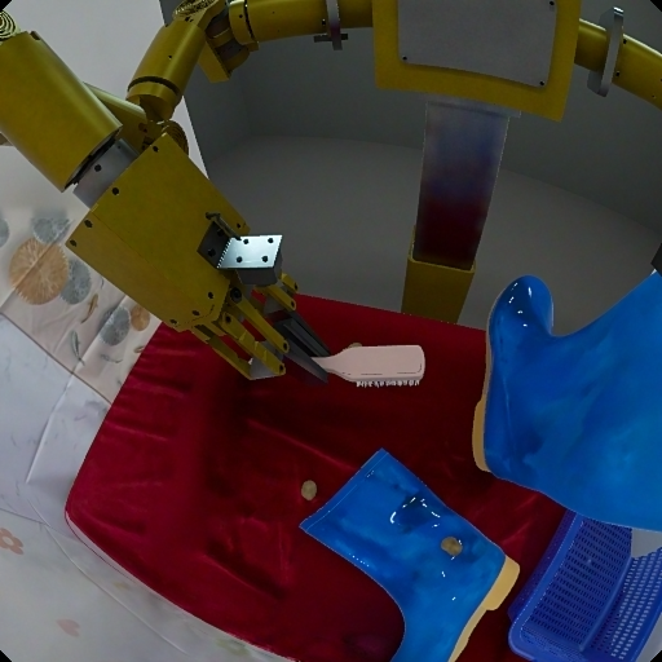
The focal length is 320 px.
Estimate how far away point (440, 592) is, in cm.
27.1
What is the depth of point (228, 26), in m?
0.337
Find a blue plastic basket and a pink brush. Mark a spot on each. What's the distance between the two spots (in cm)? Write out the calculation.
Blue plastic basket: pixel (521, 619), depth ≈ 20.2 cm
Pink brush: pixel (383, 366), depth ≈ 28.3 cm
Gap across the image ≈ 33.7 cm
Depth gap = 28.3 − 20.2 = 8.1 cm
Total distance = √(gap across the image² + depth gap²) = √(33.7² + 8.1²) = 34.7 cm
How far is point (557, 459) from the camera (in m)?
0.154
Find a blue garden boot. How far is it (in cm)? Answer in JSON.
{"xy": [376, 528], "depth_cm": 36.3}
